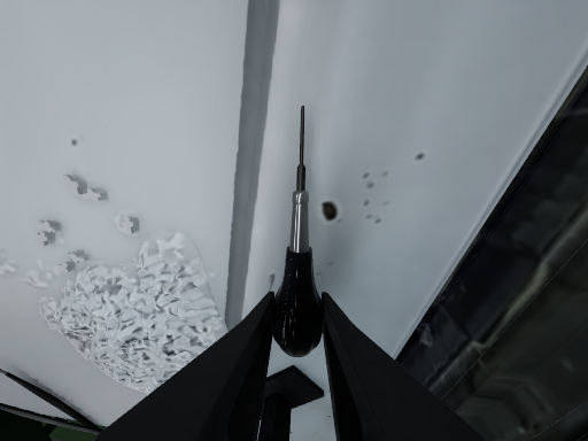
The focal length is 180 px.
Does the black tweezers at (x=79, y=418) lie farther from the camera than the point at (x=583, y=128)? Answer yes or no. yes
How far is the black screwdriver at (x=303, y=301) from where the picture was taken? I need it in inches. Reply in plain English. Roughly 3.2 inches.
Do you think the point at (x=116, y=417) or the point at (x=204, y=85) is closer to the camera? Reply in plain English. It's the point at (x=204, y=85).
